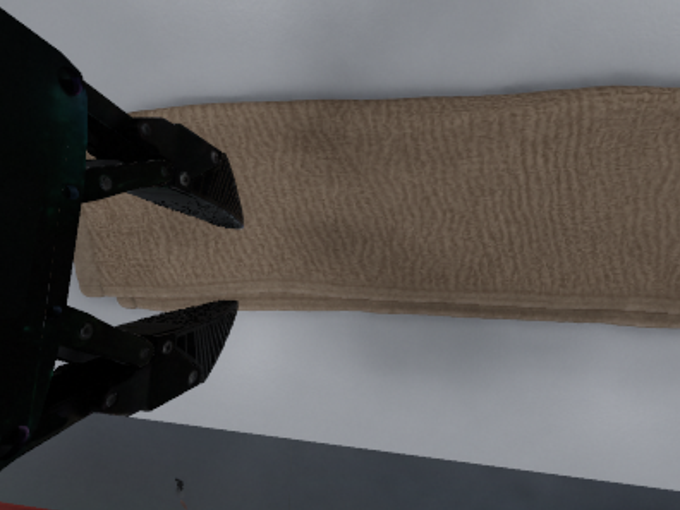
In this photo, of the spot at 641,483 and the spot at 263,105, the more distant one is the spot at 641,483.
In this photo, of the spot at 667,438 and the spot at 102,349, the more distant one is the spot at 667,438.
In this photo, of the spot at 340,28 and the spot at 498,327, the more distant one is the spot at 498,327.
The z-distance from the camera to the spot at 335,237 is 0.256 m.
